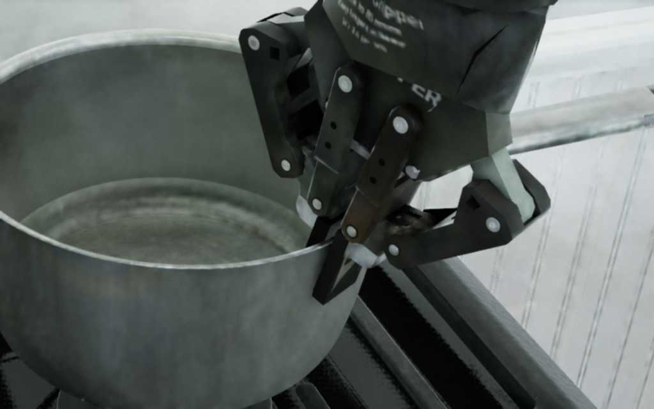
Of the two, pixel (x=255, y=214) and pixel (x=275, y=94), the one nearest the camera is pixel (x=275, y=94).
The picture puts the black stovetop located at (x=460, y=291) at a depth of 26 inches.
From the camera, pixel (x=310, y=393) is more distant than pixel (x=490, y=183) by 6 inches.
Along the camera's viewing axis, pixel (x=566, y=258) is 46 inches out.
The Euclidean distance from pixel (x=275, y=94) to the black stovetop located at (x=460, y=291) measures 9 inches.
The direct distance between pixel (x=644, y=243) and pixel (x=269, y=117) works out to 32 inches.
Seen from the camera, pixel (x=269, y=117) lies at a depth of 18 inches.
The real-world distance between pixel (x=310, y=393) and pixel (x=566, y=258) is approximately 25 inches.
